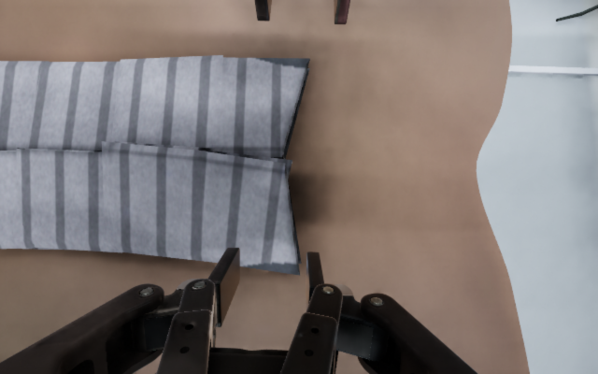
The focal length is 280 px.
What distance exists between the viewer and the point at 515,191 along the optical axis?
0.959 metres

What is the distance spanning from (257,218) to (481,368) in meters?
0.202

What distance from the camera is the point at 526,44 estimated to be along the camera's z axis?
100.6 centimetres

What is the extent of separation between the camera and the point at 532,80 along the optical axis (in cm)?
99.4

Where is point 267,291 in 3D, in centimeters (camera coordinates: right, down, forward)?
(-2.4, 8.0, 21.8)

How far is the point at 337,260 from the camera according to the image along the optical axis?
22.0 cm

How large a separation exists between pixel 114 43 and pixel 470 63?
29.5cm

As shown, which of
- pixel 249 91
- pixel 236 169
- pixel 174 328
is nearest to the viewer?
pixel 174 328

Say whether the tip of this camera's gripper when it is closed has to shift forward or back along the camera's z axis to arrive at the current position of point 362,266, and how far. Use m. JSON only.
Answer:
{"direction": "forward", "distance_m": 0.058}

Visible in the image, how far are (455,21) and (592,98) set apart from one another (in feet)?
3.861

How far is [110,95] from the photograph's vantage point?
219 millimetres

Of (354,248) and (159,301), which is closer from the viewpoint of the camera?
(159,301)

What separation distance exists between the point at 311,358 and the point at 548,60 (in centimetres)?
136.7

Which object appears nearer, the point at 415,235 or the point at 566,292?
the point at 415,235

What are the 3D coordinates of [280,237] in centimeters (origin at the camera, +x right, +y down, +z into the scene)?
(-1.3, 3.5, 19.9)

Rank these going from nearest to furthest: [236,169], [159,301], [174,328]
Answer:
[174,328] → [159,301] → [236,169]

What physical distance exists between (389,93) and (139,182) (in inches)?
7.93

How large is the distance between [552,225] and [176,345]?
1.240 m

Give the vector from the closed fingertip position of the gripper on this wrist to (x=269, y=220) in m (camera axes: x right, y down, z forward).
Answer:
(-0.006, -0.022, 0.035)

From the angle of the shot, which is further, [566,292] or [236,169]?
[566,292]

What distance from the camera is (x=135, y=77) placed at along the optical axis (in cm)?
21.6

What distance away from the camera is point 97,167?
0.673 feet

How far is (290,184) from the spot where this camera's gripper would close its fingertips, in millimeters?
79

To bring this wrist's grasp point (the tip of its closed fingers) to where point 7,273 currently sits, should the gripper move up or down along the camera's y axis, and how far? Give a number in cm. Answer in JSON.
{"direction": "down", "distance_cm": 2.2}

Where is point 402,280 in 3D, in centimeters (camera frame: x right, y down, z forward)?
(7.9, 7.1, 21.9)

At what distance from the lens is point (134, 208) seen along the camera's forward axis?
0.661ft

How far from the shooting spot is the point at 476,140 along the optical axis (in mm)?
229
